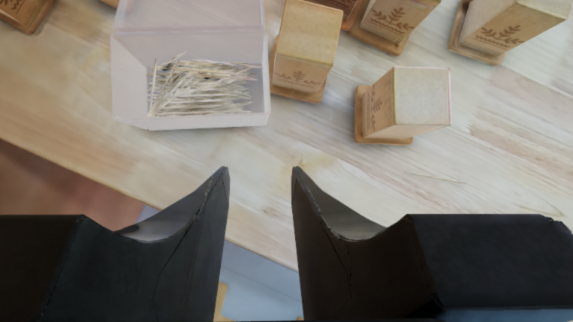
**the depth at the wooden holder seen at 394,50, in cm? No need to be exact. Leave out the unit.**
32

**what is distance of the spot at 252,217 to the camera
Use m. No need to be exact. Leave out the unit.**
0.32

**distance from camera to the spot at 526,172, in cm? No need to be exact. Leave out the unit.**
34

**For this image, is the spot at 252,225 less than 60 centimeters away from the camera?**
Yes.

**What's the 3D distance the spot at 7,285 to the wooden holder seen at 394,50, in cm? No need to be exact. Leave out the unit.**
34

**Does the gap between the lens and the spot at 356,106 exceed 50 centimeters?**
No.

